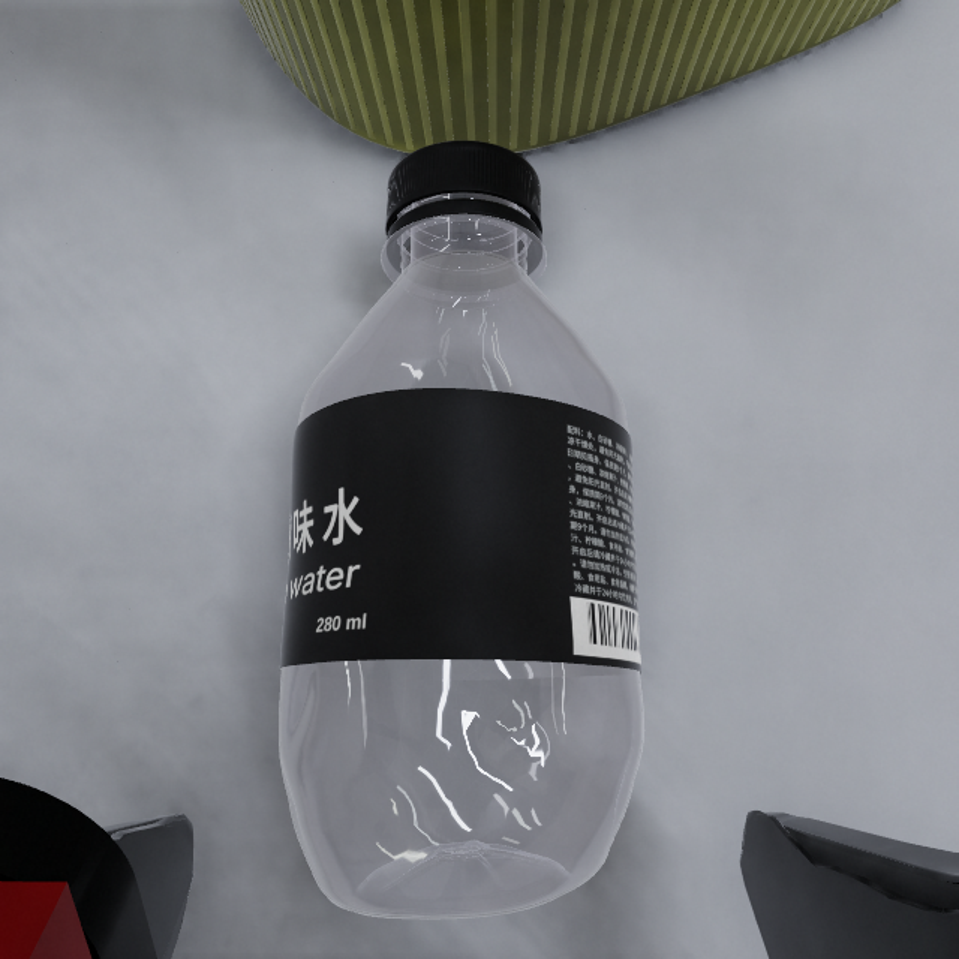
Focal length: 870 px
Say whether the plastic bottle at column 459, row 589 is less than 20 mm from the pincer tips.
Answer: No
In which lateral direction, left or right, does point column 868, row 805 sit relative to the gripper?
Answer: right
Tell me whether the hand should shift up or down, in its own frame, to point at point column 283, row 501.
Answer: up
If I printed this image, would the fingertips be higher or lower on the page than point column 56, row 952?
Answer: Higher
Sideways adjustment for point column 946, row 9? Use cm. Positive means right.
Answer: 12.4
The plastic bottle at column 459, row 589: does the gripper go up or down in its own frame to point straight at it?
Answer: up
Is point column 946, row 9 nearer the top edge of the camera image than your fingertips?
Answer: Yes
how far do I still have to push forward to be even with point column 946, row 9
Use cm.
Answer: 15.9
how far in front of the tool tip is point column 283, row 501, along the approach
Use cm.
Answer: 7.3
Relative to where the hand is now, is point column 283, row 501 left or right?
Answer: left
